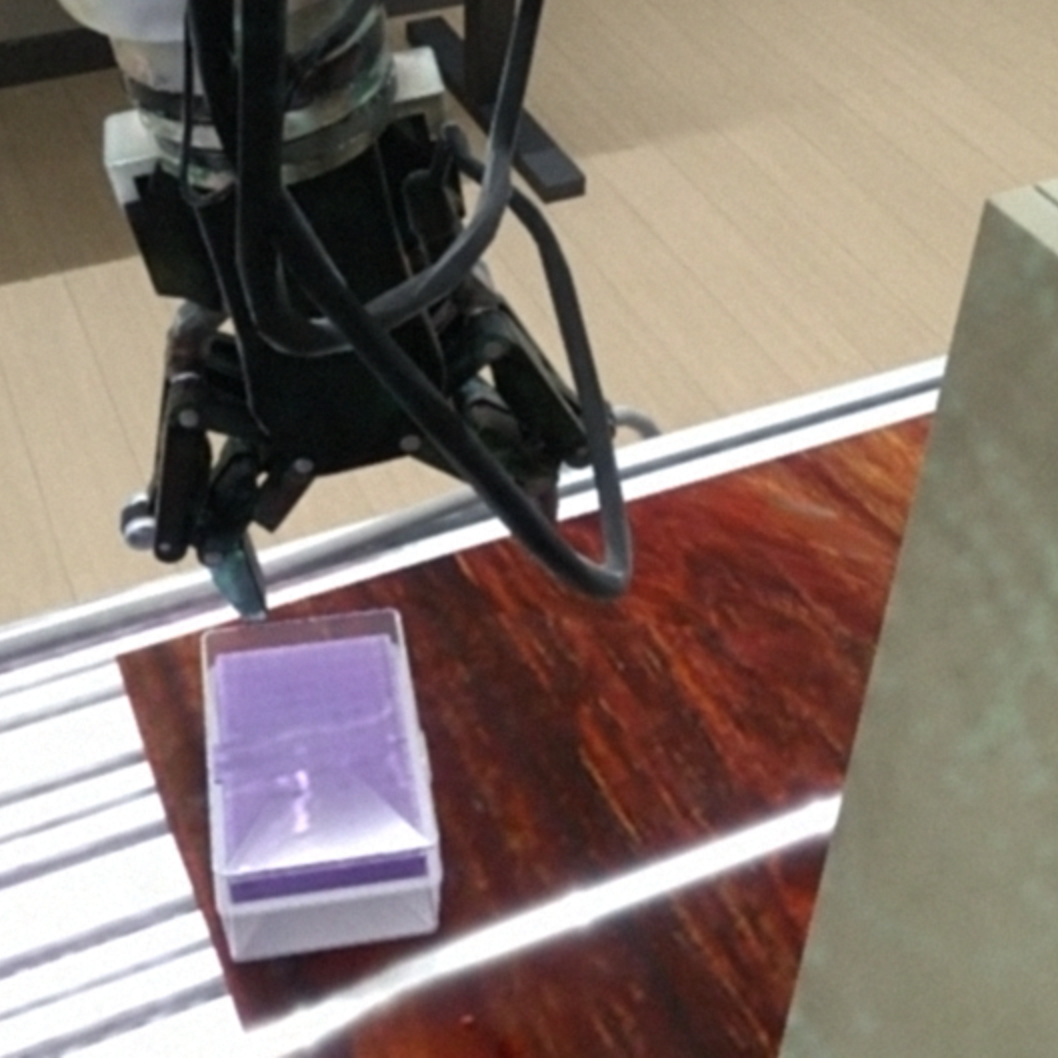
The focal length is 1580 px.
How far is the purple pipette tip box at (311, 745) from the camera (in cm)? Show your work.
Real span: about 13.4 cm
Edge pixels: (297, 620), (336, 947)
Span in the image = sqrt((336 - 297)^2 + (947 - 620)^2) = 329 px
Depth = focal length * real span / span in the image = 1580 * 13.4 / 329 = 64.4 cm
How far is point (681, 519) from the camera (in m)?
0.813
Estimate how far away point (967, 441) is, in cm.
36.1
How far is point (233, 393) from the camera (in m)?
0.480
